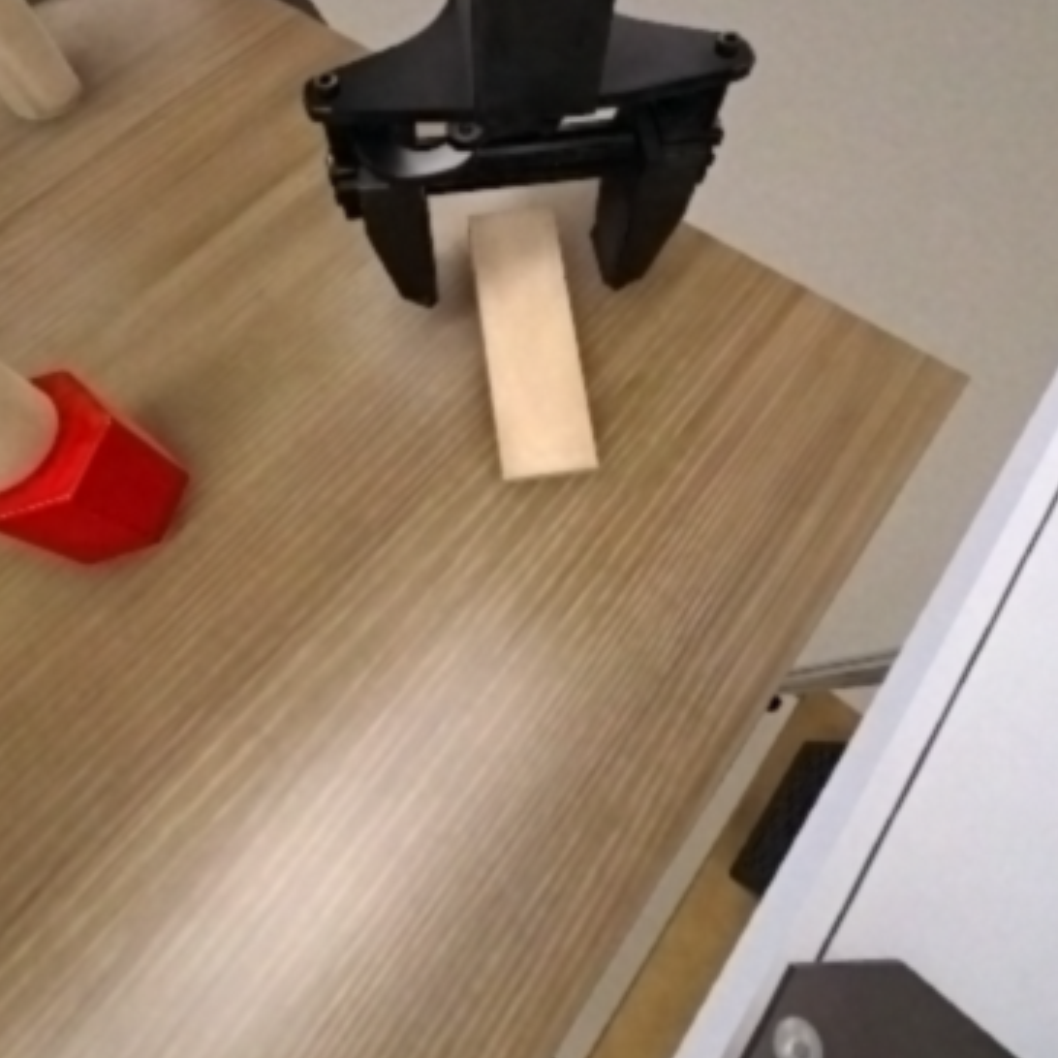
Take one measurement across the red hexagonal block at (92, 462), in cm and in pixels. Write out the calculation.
True span ≈ 4.0 cm
Endpoints: (37, 548), (124, 415)
Apparent span = √((124 − 37)² + (548 − 415)²) = 159 px
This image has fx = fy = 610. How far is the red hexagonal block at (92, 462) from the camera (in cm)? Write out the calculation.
Depth = focal length × true span ÷ apparent span = 610 × 4.0 ÷ 159 = 15.3 cm
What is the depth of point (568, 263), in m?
0.216
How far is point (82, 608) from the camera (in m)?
0.172
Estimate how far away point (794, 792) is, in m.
0.585
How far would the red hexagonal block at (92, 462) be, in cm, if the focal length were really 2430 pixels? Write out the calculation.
Depth = focal length × true span ÷ apparent span = 2430 × 4.0 ÷ 159 = 61.1 cm
